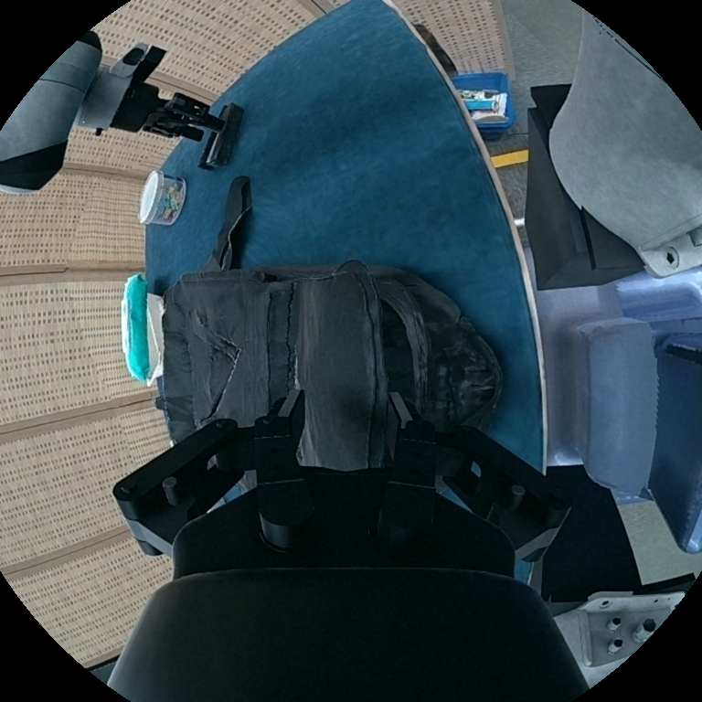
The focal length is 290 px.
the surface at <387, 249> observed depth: 24.1 cm
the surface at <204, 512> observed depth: 8.1 cm
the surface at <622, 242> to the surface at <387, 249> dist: 19.9 cm
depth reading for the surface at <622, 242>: 12.8 cm
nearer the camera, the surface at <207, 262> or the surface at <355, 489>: The surface at <355, 489>
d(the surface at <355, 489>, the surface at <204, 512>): 5.7 cm
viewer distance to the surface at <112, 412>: 74.3 cm
